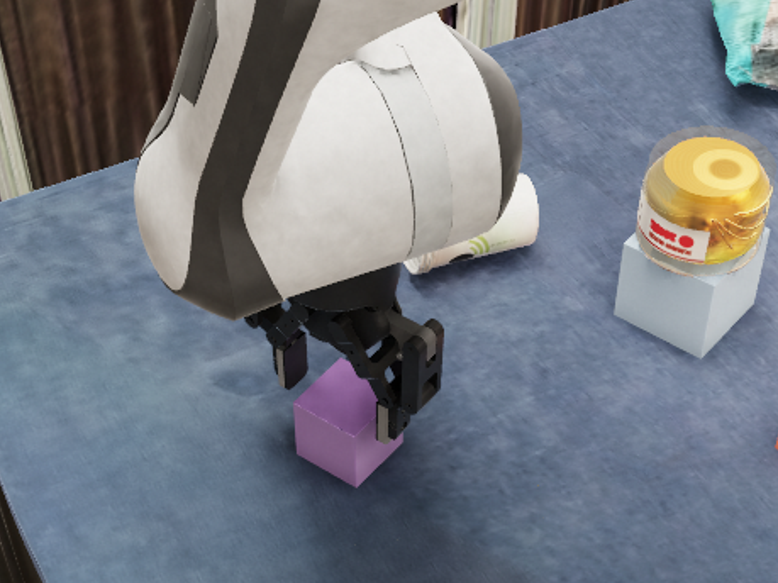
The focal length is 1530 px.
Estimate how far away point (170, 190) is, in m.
0.668
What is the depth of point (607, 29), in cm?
128.6
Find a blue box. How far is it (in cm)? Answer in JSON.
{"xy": [672, 309], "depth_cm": 103.7}
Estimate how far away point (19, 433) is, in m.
1.054
